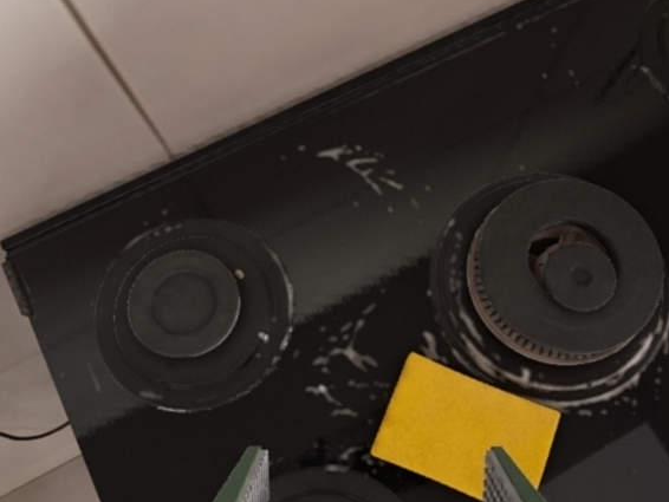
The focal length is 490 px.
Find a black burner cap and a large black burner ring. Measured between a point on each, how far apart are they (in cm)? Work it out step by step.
Black burner cap: pixel (193, 286), depth ≈ 37.2 cm
Large black burner ring: pixel (560, 330), depth ≈ 35.8 cm
Gap in the image plane ≈ 27.6 cm
Depth gap = 37.2 - 35.8 = 1.4 cm
Straight-line distance = sqrt(gap in the image plane^2 + depth gap^2) = sqrt(27.6^2 + 1.4^2) = 27.6 cm
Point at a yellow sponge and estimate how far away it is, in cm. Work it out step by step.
Pixel: (454, 421)
Edge pixels: (390, 403), (544, 466)
Span in pixels = sqrt((544 - 390)^2 + (466 - 403)^2) = 166 px
True span ≈ 11.8 cm
Distance from the camera = focal length * true span / span in pixels = 490 * 11.8 / 166 = 34.8 cm
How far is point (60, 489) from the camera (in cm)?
120.8
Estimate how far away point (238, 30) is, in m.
0.346
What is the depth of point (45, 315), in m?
0.392
